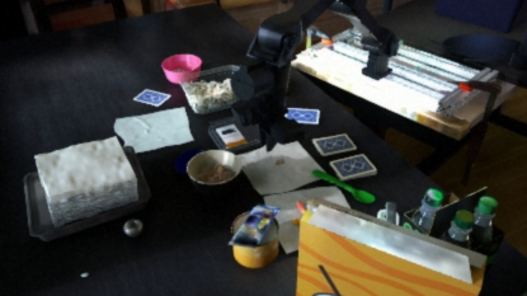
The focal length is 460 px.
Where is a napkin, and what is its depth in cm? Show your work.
Position in the image: (159, 128)
Edges: (120, 137), (189, 124)
Span in pixels = √((189 - 120)² + (137 - 124)²) = 70 px
Actual span ≈ 17.3 cm
Depth = focal length · actual span / span in pixels = 460 · 17.3 / 70 = 113.7 cm
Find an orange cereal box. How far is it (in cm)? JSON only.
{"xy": [360, 289], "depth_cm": 52.7}
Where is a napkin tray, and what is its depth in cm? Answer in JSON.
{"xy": [37, 221], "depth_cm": 88.2}
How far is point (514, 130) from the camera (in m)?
2.23
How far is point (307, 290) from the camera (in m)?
0.58
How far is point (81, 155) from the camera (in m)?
0.94
